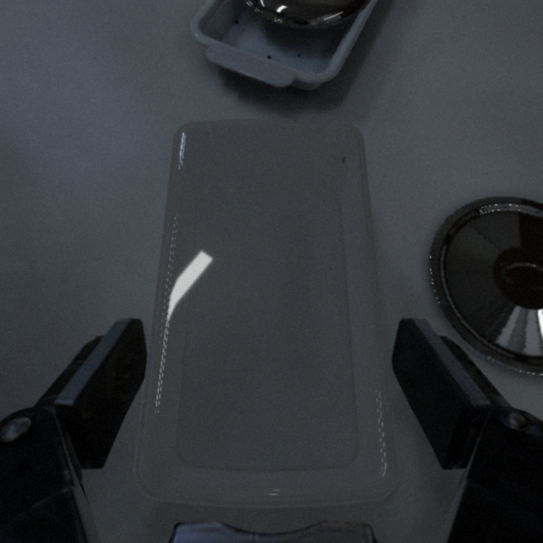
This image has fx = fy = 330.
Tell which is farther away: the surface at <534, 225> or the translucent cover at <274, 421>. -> surface at <534, 225>
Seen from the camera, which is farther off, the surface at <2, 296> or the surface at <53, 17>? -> surface at <53, 17>
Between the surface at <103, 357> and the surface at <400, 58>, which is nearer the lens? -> surface at <103, 357>
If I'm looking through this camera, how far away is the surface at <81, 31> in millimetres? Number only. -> 238
